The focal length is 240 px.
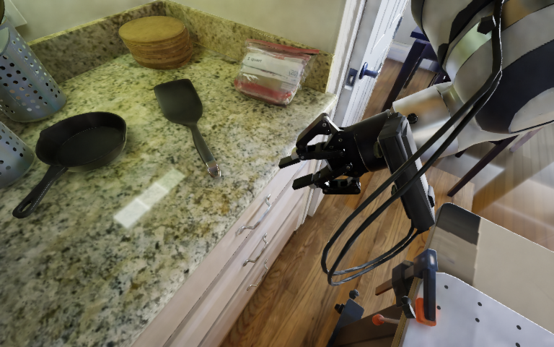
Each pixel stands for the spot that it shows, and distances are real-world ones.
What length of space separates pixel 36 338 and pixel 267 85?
1.902ft

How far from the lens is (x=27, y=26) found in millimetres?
555

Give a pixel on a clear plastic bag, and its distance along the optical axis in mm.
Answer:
(272, 71), 586 mm

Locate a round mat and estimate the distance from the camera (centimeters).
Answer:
(164,27), 68.8 centimeters

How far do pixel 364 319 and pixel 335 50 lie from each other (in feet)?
2.632

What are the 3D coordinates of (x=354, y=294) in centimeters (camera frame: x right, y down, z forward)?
(9.3, 14.5, 28.4)

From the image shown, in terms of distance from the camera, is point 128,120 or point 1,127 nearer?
point 1,127

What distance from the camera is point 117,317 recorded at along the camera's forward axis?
1.031ft

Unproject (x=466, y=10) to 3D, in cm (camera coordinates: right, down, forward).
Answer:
(15.4, -13.3, 19.4)

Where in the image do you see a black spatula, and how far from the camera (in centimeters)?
(179, 100), 59.3 centimeters

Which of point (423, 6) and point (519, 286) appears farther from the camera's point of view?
point (519, 286)

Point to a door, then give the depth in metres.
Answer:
[380, 14], 0.631 metres

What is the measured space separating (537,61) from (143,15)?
921 millimetres

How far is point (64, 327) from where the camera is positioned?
12.02 inches

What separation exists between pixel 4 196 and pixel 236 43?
629 millimetres

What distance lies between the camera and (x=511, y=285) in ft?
1.260

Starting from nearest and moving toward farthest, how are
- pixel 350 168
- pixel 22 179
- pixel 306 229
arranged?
1. pixel 350 168
2. pixel 22 179
3. pixel 306 229

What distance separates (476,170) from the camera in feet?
4.483

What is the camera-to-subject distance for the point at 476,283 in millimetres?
384

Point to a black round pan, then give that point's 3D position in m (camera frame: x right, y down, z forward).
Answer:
(97, 150), at (-0.370, -0.048, 0.490)

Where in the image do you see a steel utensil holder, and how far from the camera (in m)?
(25,108), 0.513 m

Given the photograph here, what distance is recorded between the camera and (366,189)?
1.583 metres

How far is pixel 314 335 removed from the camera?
1.073 meters
